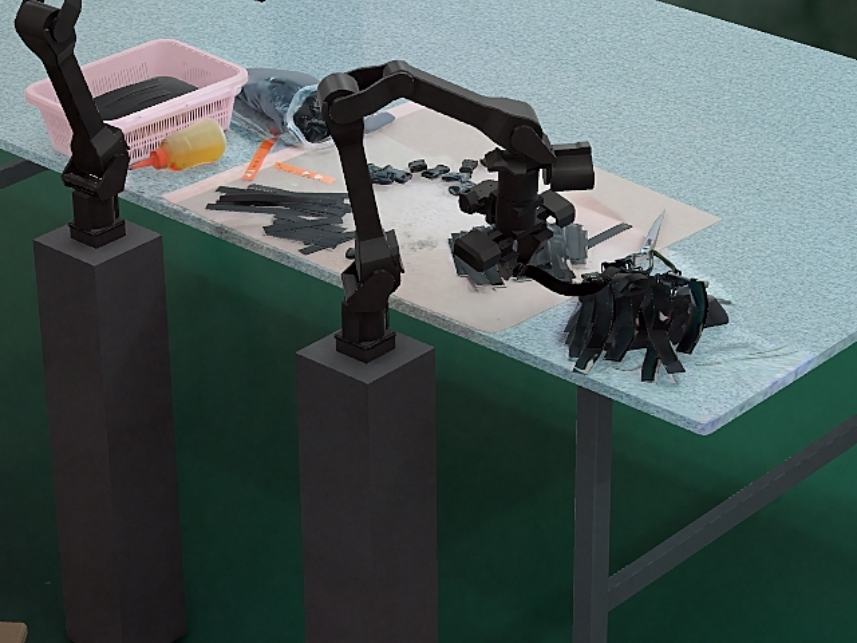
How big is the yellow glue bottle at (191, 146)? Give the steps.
Real size ≈ 10.3 cm
Opposite edges: (166, 156), (224, 134)
Size in the image = √((224 − 166)² + (156 − 134)²) = 62 px
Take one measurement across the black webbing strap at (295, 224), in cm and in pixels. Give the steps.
Real size ≈ 12.2 cm
Opposite edges: (263, 229), (341, 219)
Size in the image = √((341 − 263)² + (229 − 219)²) = 79 px
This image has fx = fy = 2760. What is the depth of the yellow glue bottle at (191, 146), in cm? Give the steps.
Distance from the camera = focal length × real size ÷ size in the image = 2760 × 10.3 ÷ 62 = 458.5 cm
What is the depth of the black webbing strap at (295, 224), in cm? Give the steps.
Distance from the camera = focal length × real size ÷ size in the image = 2760 × 12.2 ÷ 79 = 426.2 cm
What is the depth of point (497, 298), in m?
4.031
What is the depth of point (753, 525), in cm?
486.1
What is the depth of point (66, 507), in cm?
442.9
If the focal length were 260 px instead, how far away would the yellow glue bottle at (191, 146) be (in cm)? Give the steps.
Distance from the camera = focal length × real size ÷ size in the image = 260 × 10.3 ÷ 62 = 43.2 cm
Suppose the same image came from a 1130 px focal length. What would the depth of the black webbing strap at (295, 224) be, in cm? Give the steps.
Distance from the camera = focal length × real size ÷ size in the image = 1130 × 12.2 ÷ 79 = 174.5 cm
